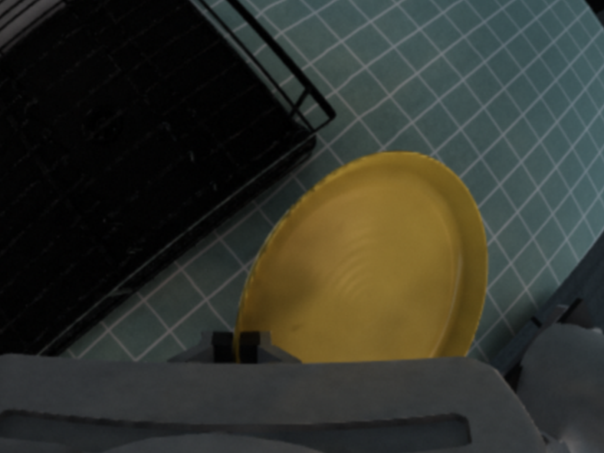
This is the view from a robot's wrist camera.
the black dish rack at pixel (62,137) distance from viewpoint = 15.5 inches
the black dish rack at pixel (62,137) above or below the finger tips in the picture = above
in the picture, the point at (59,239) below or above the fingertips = above
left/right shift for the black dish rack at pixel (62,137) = 7.2 inches left
